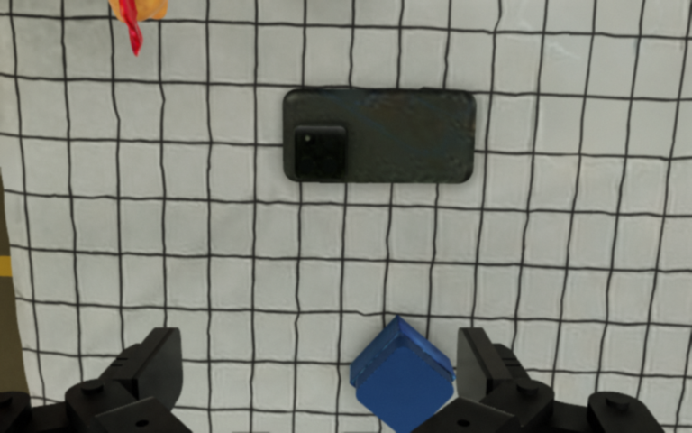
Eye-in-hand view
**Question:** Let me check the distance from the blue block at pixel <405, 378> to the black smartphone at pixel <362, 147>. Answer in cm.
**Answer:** 18.5 cm

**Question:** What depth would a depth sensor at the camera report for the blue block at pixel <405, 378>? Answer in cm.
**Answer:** 45.7 cm

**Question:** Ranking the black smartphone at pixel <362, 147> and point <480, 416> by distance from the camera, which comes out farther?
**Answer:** The black smartphone at pixel <362, 147>

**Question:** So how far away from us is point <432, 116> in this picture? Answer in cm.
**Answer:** 46.8 cm

